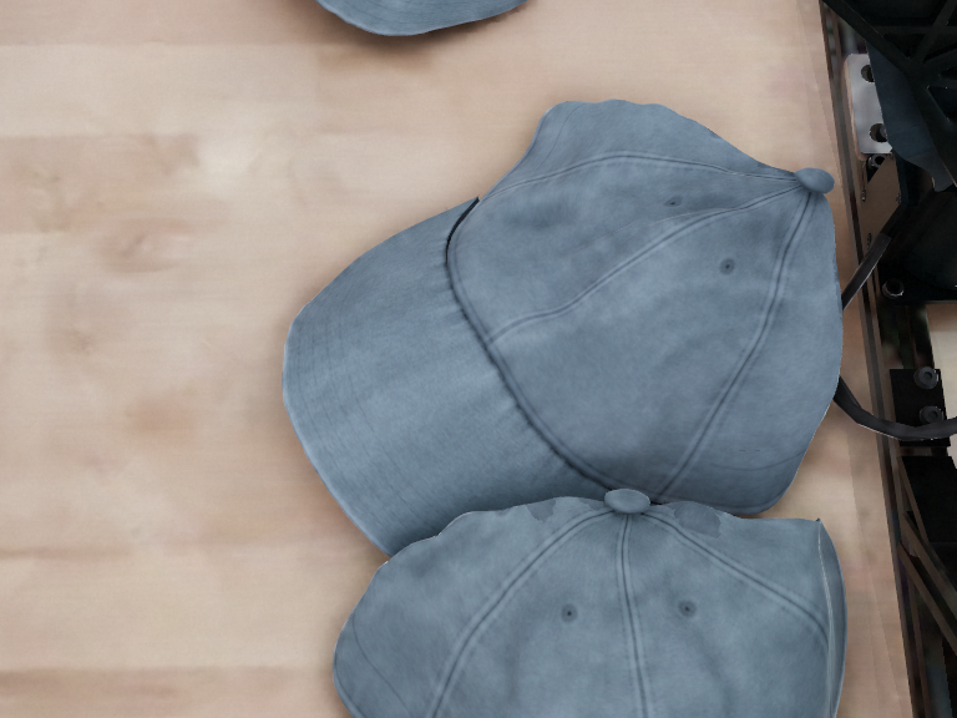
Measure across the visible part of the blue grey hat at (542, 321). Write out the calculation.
Real size ≈ 21.4 cm
Opposite edges: (284, 351), (839, 287)
Apparent size = √((839 - 284)² + (351 - 287)²) = 559 px
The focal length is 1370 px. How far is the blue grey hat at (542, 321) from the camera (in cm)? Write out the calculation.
Depth = focal length × real size / apparent size = 1370 × 21.4 / 559 = 52.4 cm
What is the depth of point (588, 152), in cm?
55.6
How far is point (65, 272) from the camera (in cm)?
57.8
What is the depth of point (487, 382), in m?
0.512
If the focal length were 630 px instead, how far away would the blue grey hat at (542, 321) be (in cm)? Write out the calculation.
Depth = focal length × real size / apparent size = 630 × 21.4 / 559 = 24.1 cm
